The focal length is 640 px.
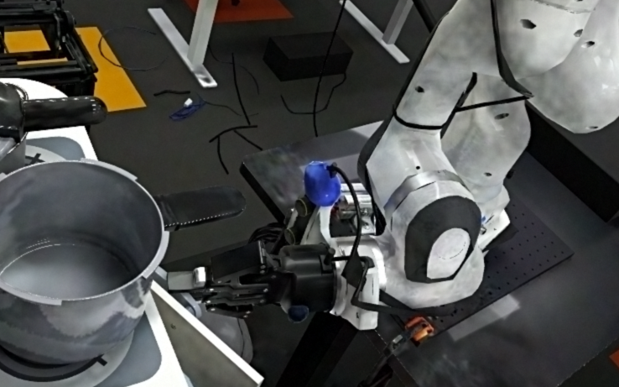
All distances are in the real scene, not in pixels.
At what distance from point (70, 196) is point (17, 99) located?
9.5 centimetres

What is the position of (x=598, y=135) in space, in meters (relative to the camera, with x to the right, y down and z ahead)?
(0.640, -0.128, 1.421)

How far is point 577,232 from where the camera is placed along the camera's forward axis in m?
1.299

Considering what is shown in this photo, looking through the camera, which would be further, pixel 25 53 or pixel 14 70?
pixel 25 53

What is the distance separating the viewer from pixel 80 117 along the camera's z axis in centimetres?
52.1

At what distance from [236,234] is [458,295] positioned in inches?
69.82

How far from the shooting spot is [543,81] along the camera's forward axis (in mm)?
792

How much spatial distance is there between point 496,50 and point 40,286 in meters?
0.406

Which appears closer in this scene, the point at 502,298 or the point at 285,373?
the point at 502,298

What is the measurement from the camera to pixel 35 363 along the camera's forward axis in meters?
0.444

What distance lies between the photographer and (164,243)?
440 millimetres

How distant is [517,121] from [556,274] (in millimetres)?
414

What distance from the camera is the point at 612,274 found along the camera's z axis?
123.8 cm

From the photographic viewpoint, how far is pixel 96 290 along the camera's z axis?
0.496 meters

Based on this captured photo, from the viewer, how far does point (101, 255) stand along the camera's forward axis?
519 millimetres

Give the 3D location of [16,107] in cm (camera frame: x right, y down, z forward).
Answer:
(-23.2, -6.8, 50.3)

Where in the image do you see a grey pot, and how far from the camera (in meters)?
(38, 258), 0.500 meters

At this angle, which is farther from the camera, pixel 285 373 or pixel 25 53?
pixel 285 373
